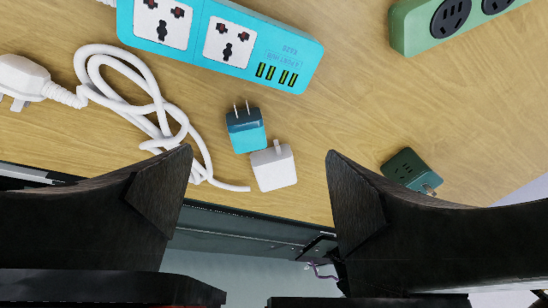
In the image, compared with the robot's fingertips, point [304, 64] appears higher.
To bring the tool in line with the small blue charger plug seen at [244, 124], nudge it left.
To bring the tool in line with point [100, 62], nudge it left.
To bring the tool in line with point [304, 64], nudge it right.
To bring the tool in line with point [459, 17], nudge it right.
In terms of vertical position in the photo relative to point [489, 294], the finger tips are further up.
